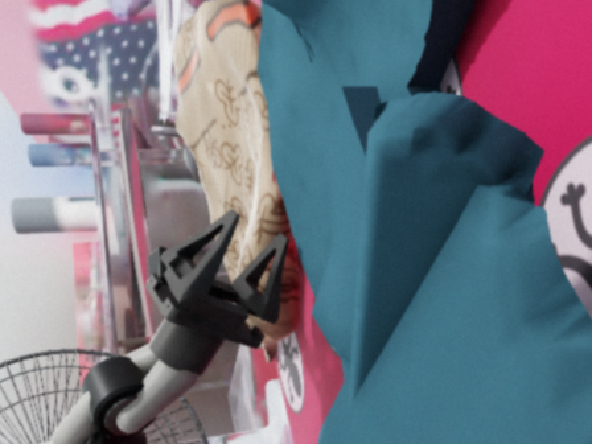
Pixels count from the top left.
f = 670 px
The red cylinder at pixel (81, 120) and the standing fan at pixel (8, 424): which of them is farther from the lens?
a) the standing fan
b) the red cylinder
b) the red cylinder
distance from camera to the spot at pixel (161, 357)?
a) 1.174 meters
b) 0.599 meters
b) 0.599 meters
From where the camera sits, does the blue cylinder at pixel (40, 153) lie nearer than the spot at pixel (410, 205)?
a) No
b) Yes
a) No
